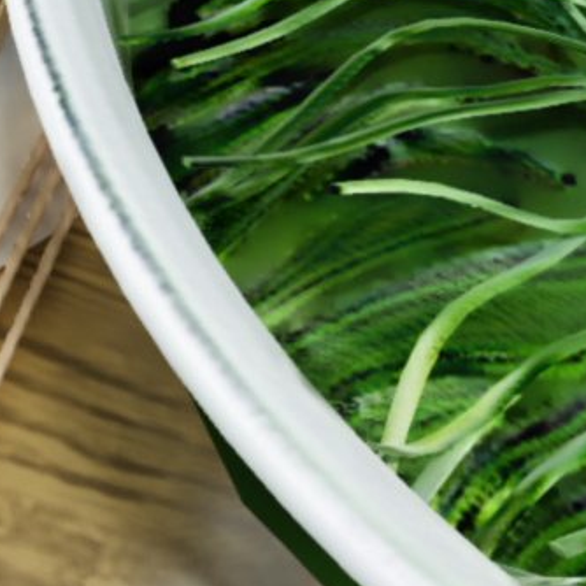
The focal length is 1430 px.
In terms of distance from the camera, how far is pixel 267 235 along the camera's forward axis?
267 millimetres

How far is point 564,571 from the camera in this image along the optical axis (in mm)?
254

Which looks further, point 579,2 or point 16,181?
point 16,181

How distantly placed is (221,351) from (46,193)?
14.7cm

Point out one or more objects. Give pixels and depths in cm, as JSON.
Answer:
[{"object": "skewers", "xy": [34, 293], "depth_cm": 31.8}]

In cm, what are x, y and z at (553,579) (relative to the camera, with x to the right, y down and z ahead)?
(3.2, 3.5, 18.1)

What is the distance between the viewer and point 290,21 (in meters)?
0.273

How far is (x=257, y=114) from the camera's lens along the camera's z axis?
279 mm

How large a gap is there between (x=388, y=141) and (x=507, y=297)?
38 millimetres

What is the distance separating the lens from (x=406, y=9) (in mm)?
290

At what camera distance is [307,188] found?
10.73 inches

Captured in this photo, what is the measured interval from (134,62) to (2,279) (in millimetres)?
63

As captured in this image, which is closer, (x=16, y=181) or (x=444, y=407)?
(x=444, y=407)

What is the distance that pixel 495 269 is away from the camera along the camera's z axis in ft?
0.893

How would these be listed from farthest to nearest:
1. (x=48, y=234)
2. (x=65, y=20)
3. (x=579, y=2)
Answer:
(x=48, y=234) → (x=579, y=2) → (x=65, y=20)

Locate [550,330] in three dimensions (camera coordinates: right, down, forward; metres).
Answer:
(0.048, 0.007, 0.271)

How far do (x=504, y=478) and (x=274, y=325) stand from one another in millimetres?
49

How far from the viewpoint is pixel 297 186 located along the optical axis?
0.894 feet
